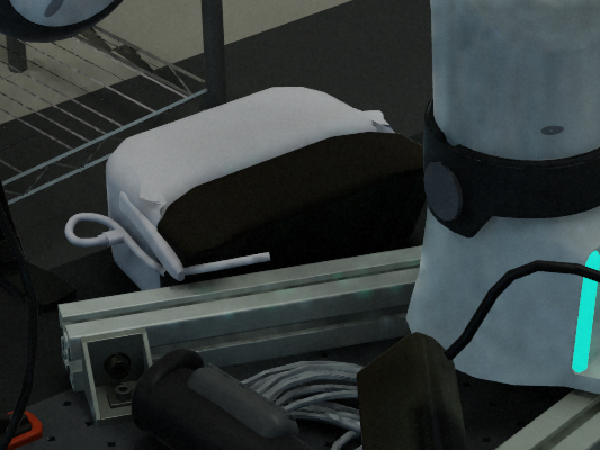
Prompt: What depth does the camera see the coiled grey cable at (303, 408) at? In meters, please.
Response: 1.5

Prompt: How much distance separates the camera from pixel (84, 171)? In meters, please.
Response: 3.2

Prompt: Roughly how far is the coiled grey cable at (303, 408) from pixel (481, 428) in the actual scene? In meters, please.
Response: 0.1

